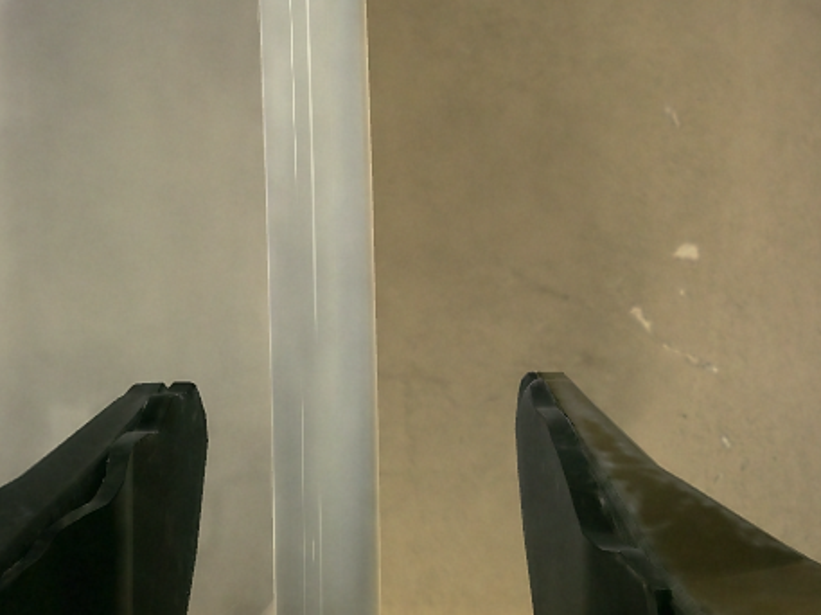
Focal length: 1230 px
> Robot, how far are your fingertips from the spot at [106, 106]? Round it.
20 cm.
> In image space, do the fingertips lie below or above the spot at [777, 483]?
Above.
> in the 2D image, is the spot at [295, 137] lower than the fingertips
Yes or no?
No.
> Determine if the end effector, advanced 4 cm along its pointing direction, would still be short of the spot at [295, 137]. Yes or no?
No.
